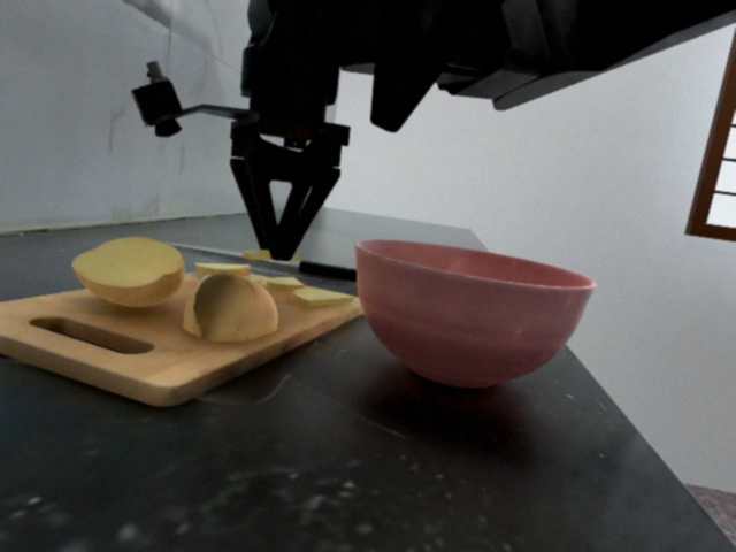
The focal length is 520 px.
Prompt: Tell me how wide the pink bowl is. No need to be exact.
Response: Something like 12 cm.

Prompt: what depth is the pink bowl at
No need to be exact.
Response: It's 27 cm away.

